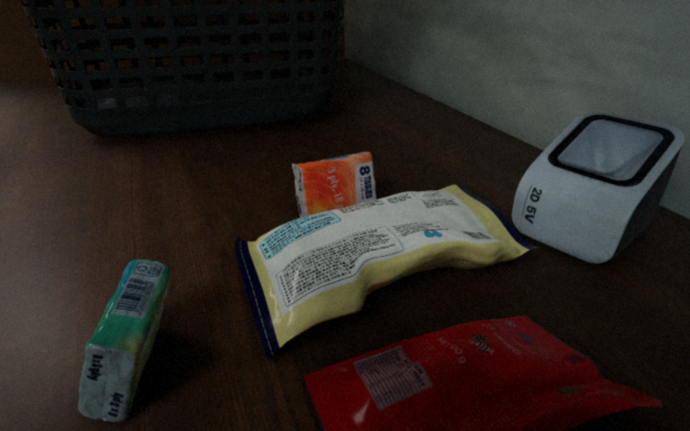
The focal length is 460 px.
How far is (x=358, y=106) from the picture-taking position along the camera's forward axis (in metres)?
0.74

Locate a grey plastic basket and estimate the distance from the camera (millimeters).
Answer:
(284, 97), 620 millimeters

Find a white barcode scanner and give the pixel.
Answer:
(563,191)

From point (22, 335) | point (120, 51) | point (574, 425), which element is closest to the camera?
point (574, 425)

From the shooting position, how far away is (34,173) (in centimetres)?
51.0

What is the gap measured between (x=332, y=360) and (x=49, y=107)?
686 millimetres

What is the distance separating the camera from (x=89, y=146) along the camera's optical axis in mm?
582

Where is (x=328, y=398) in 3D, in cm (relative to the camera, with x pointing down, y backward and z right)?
(10.0, -25.4, -0.9)

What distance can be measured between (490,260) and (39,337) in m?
0.30

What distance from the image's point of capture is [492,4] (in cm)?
61.7

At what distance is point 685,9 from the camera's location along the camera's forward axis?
1.327 feet

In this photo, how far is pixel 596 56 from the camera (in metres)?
0.49

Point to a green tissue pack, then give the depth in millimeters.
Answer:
(147,292), 258 millimeters

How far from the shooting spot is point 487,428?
0.23 m

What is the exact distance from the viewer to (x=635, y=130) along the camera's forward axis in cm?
39.9

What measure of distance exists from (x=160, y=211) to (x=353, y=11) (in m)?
0.74

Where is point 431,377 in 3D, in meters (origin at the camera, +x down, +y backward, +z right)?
(0.086, -0.246, 0.046)

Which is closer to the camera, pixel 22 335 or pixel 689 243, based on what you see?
pixel 22 335

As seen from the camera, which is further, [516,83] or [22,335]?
[516,83]

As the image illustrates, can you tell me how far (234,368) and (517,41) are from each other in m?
0.53
